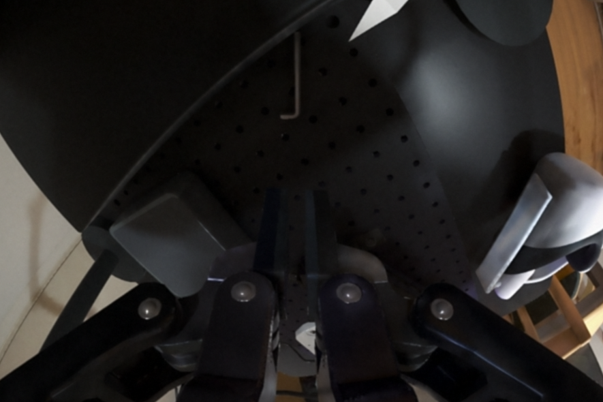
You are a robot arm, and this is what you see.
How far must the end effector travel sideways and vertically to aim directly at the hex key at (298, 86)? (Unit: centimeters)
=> Right 0.0 cm / up 2.4 cm
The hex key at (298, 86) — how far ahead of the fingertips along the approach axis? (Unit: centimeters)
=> Approx. 10.9 cm
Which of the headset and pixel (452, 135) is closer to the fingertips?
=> Pixel (452, 135)
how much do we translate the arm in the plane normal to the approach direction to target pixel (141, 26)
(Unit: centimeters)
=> Left 7.2 cm / up 7.1 cm
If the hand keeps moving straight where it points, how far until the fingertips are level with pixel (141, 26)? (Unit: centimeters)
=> Approx. 4.2 cm
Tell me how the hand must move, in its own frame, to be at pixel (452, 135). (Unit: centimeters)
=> Right 13.2 cm / down 1.1 cm / forward 11.8 cm
